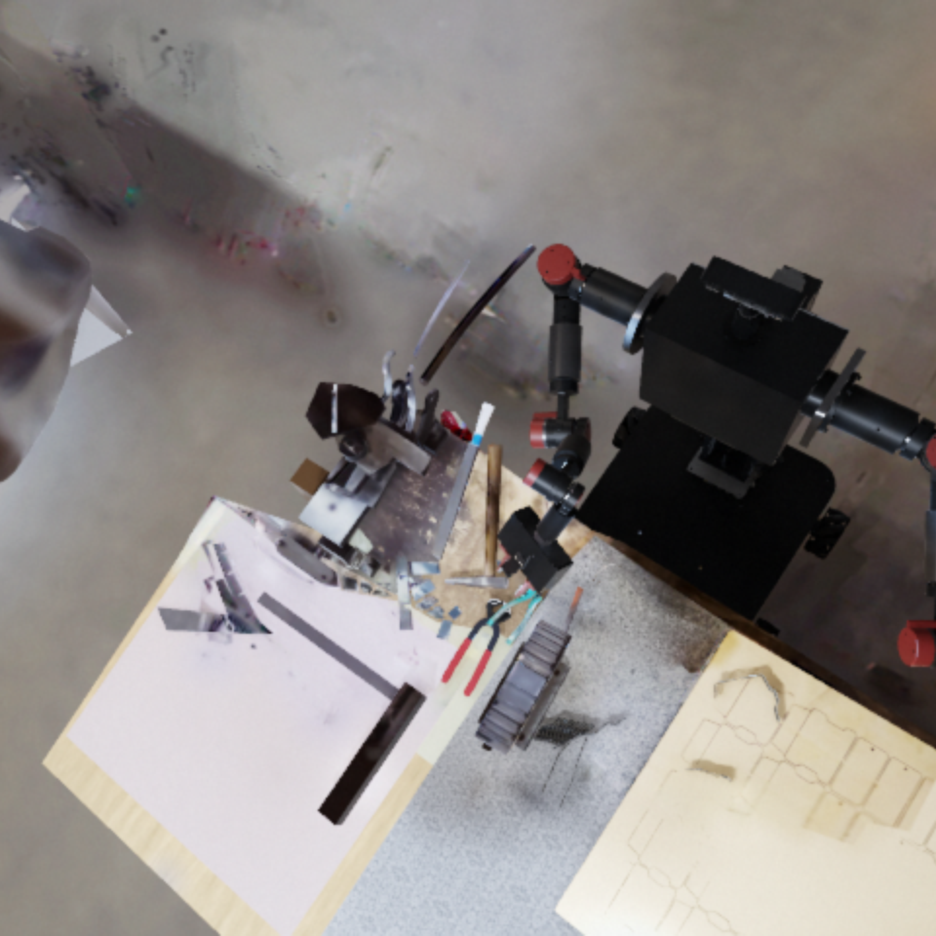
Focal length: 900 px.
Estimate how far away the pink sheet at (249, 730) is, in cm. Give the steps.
Actual size: about 62.8 cm
Opposite edges: (176, 838), (345, 591)
Size in the image = sqrt((345 - 176)^2 + (838 - 591)^2) = 299 px
Distance from the camera = focal length * actual size / size in the image = 900 * 62.8 / 299 = 189.0 cm
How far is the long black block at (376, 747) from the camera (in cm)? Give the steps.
Actual size: about 30.6 cm
Opposite edges: (328, 820), (416, 688)
Size in the image = sqrt((416 - 328)^2 + (820 - 688)^2) = 159 px
Distance from the camera = focal length * actual size / size in the image = 900 * 30.6 / 159 = 173.2 cm
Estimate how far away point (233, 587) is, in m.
2.068
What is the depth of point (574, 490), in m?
1.561
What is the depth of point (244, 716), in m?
1.963
